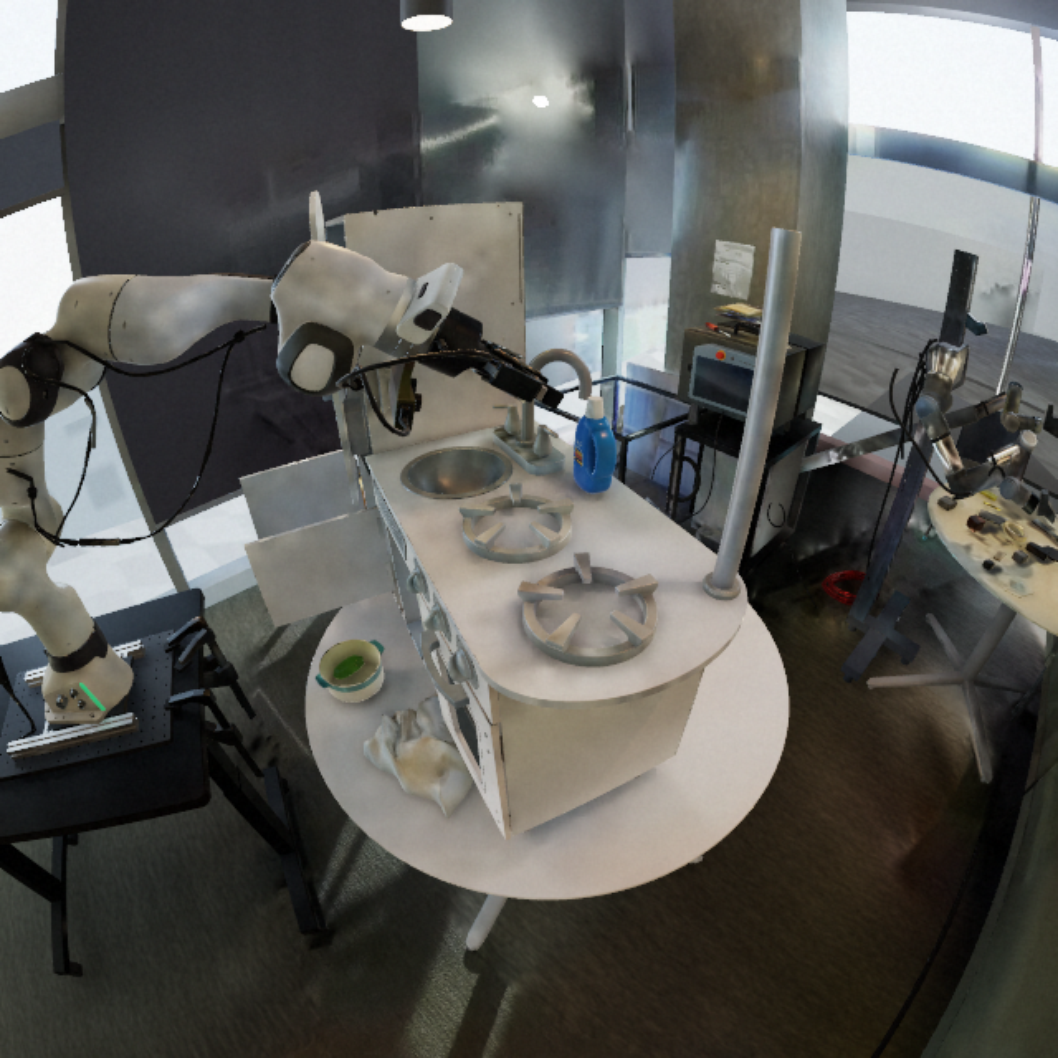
Input: How far is the sink basin near (458, 475) from where the picture was taken? Give it in inches. No need to be exact.
Output: 33
Input: Quick question, how long is the blue bottle near (592, 435)? Give it in inches. No need to be exact.
Output: 4
